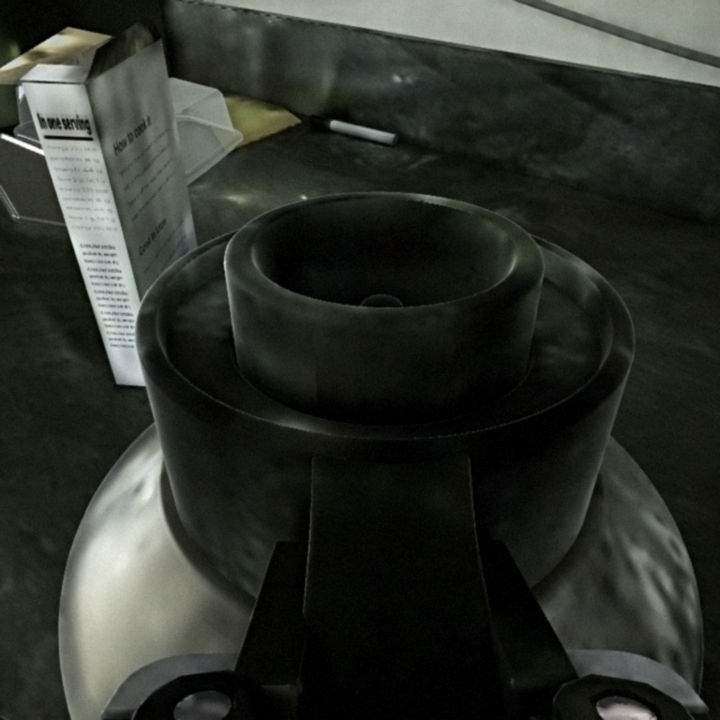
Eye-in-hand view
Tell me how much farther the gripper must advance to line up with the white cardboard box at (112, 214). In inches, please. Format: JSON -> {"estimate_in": 7.9}
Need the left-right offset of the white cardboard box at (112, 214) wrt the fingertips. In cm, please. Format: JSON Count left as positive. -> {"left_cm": 12.3}
